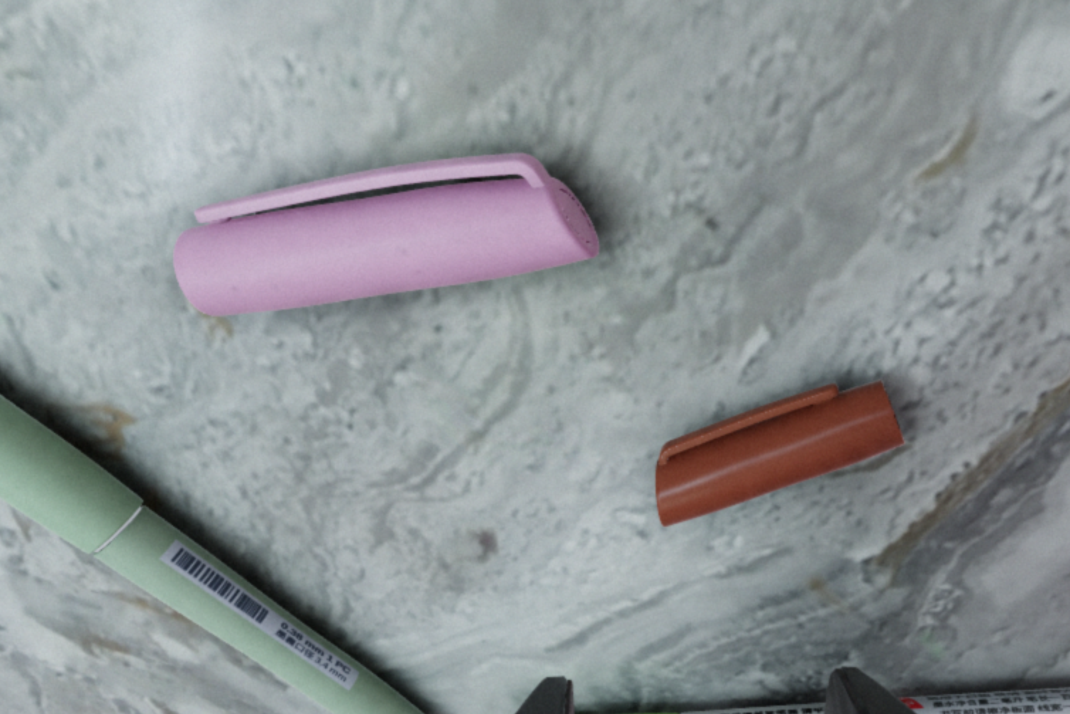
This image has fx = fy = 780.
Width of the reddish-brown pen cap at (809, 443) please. 1.4 centimetres
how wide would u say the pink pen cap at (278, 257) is 1.7 centimetres
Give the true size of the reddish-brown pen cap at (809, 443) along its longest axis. 3.9 centimetres
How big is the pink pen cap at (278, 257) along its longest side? 5.8 centimetres
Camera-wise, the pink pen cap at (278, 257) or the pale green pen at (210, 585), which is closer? the pink pen cap
